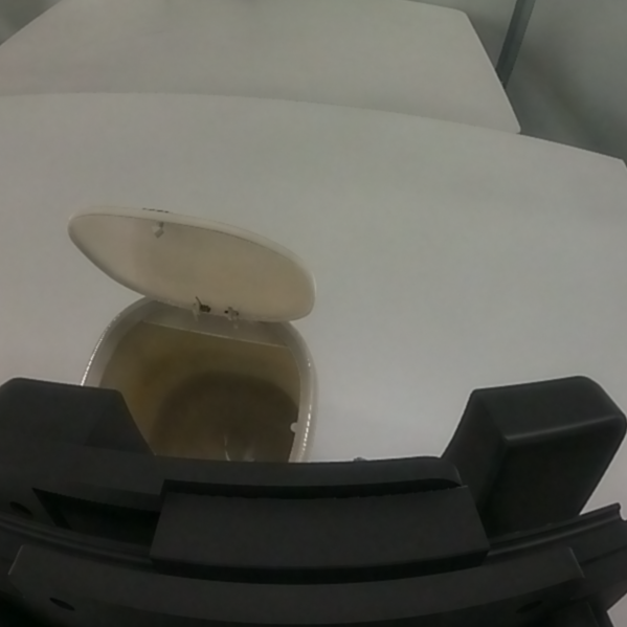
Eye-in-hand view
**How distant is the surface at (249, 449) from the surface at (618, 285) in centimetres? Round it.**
46

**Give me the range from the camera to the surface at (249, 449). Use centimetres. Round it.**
33

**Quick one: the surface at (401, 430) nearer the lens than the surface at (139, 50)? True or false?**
True.

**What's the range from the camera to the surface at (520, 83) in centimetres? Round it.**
104

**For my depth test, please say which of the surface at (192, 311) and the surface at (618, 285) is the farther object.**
surface at (618, 285)

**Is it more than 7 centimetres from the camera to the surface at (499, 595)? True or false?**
False.

